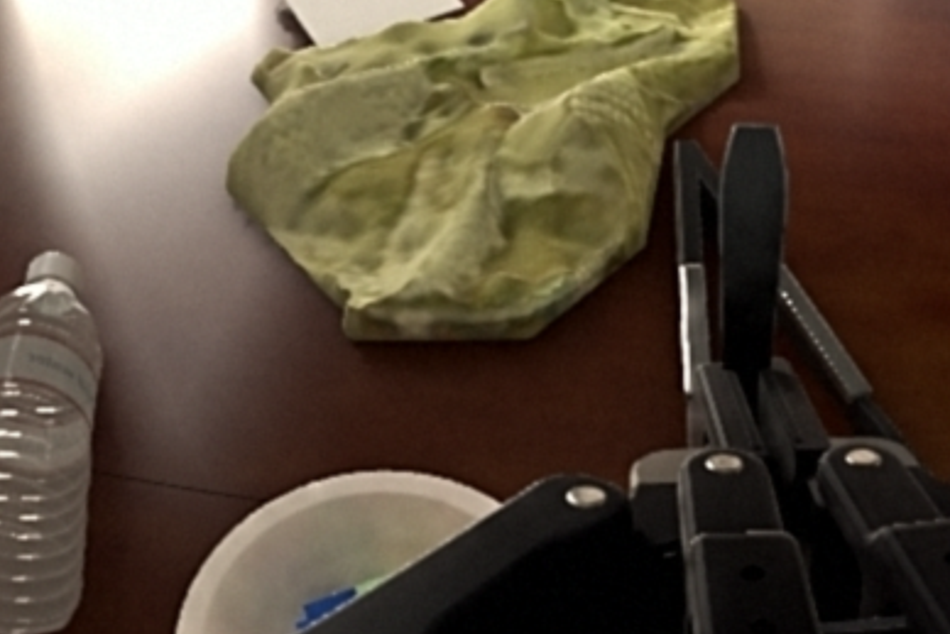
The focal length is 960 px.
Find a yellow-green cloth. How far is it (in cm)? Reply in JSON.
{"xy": [554, 143], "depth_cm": 49.5}
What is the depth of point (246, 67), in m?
0.648
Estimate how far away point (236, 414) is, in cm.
40.4
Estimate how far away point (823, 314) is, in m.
0.463
